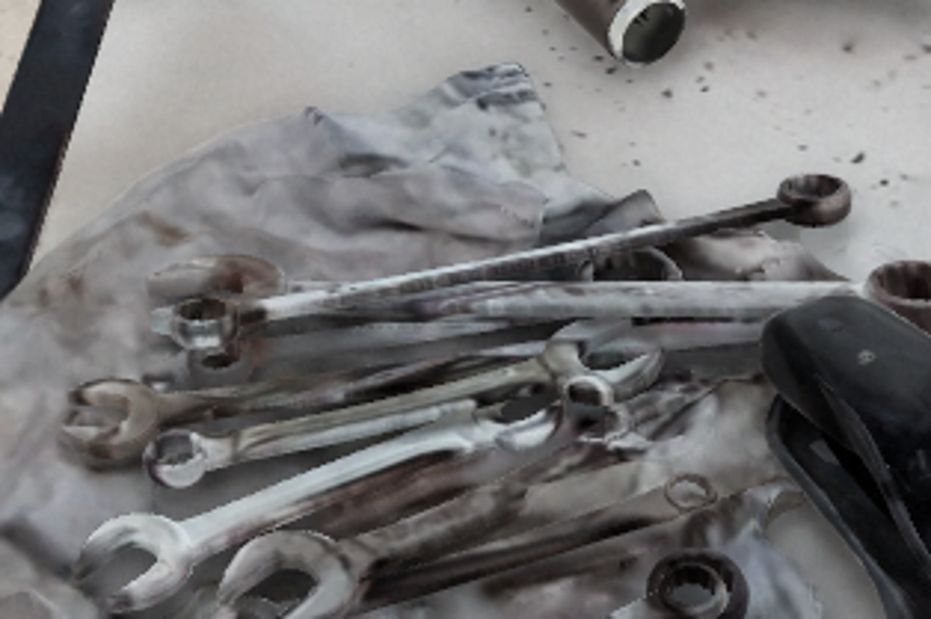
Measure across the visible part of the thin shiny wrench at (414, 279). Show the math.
Physical span ≈ 21.1 cm
Edges: (169, 328), (853, 192)
Span in the image = √((853 − 169)² + (328 − 192)²) = 697 px
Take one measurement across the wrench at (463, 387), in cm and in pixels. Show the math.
Physical span ≈ 14.8 cm
Edges: (145, 449), (665, 349)
Span in the image = √((665 − 145)² + (449 − 349)²) = 530 px
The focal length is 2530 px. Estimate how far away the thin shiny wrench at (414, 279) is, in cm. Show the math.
Depth = focal length × physical span ÷ span in the image = 2530 × 21.1 ÷ 697 = 76.6 cm
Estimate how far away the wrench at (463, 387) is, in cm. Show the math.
Depth = focal length × physical span ÷ span in the image = 2530 × 14.8 ÷ 530 = 70.6 cm
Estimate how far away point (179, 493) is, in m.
0.69
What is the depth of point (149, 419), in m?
0.71
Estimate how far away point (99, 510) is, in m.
0.69
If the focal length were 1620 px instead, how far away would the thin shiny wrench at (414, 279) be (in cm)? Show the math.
Depth = focal length × physical span ÷ span in the image = 1620 × 21.1 ÷ 697 = 49.0 cm
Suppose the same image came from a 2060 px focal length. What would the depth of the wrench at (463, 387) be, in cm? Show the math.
Depth = focal length × physical span ÷ span in the image = 2060 × 14.8 ÷ 530 = 57.5 cm
